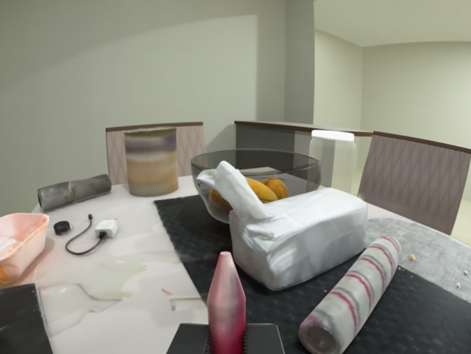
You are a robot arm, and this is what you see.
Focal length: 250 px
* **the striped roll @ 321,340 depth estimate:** 0.220 m.
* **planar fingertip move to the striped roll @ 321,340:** 0.085 m to the right and 0.126 m down.
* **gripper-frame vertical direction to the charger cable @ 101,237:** Down.
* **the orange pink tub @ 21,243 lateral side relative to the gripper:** Left.
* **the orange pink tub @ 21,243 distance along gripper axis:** 0.207 m.
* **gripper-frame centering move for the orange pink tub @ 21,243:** 0.343 m to the left and 0.058 m down.
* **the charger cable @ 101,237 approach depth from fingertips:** 0.351 m.
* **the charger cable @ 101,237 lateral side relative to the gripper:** Left.
